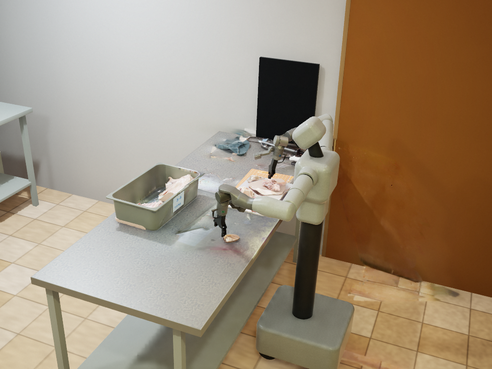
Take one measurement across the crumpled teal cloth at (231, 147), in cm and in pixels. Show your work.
Physical span ≈ 23.3 cm
Edges: (216, 147), (248, 147)
Apparent span = 248 − 216 = 32 px
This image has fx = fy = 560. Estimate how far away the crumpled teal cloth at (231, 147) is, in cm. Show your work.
Distance from the camera = focal length × physical span / apparent span = 560 × 23.3 / 32 = 407.8 cm
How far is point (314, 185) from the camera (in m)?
2.92
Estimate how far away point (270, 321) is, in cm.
337.3
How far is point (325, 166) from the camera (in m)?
2.88
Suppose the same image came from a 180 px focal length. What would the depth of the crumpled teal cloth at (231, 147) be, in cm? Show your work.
Distance from the camera = focal length × physical span / apparent span = 180 × 23.3 / 32 = 131.1 cm
